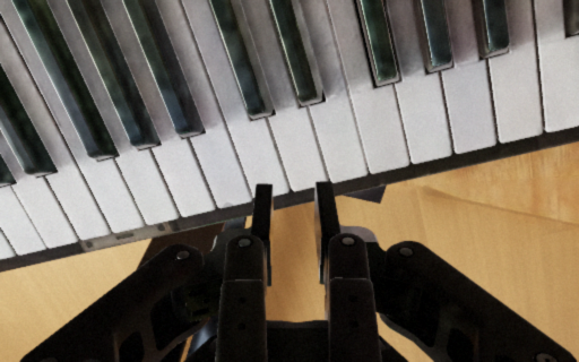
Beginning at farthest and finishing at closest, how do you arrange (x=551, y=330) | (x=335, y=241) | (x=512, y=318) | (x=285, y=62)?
(x=551, y=330)
(x=285, y=62)
(x=335, y=241)
(x=512, y=318)

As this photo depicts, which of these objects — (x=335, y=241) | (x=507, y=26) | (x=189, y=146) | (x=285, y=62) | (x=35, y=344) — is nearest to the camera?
(x=335, y=241)

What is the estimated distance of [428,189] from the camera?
1142mm

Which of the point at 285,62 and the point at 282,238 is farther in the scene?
the point at 282,238

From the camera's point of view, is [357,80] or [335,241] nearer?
[335,241]

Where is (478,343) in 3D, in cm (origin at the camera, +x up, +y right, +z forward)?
(-4.0, 4.6, 12.4)

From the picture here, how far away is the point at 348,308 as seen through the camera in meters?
0.13

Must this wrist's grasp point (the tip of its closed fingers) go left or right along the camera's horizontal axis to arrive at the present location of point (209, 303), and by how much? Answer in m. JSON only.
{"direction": "left", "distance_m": 0.027}

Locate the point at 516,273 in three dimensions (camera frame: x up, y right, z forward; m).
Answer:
(-0.226, 0.556, 1.238)

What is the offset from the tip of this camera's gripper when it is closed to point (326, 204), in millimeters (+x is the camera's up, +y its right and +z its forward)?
(1, 11, -21)

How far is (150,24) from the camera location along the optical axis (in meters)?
0.25

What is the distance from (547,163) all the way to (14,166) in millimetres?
1072

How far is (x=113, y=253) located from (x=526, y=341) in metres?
1.28

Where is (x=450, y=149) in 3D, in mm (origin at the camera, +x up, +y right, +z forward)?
(17, 88, 277)

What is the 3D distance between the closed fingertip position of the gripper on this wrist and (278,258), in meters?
1.07

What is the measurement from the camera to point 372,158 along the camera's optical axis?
0.930 feet

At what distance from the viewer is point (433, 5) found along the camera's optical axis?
0.23 meters

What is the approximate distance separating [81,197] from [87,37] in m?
0.10

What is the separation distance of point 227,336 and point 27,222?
0.827ft

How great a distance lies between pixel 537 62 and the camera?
258 millimetres

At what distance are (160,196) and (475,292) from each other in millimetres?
212

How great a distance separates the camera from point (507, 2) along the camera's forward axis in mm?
243

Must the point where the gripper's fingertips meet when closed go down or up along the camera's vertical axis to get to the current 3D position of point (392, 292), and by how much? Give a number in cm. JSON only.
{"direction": "down", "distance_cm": 2.5}

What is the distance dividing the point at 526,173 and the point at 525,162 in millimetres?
29

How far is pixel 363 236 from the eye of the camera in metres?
0.17

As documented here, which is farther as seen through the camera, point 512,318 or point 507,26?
point 507,26

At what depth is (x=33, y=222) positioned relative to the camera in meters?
0.32
